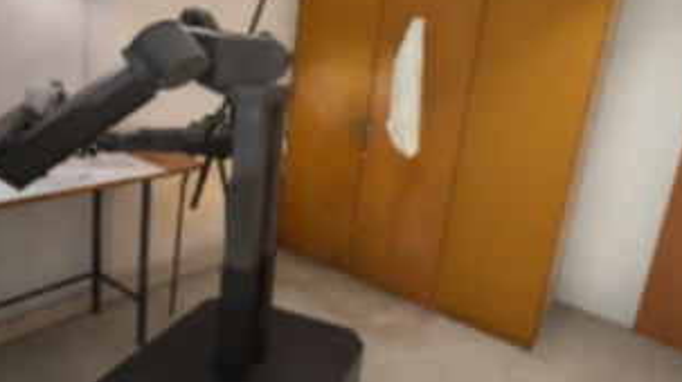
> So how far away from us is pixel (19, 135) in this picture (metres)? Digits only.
1.07
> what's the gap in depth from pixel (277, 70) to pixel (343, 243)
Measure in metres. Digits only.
1.09
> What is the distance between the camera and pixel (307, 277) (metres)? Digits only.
2.52
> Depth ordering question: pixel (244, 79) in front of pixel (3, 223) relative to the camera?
yes
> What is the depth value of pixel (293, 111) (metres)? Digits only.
2.53
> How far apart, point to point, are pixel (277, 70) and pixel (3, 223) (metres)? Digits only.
1.12
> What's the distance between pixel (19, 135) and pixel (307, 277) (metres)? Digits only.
1.63
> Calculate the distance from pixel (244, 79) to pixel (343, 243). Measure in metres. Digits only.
1.42
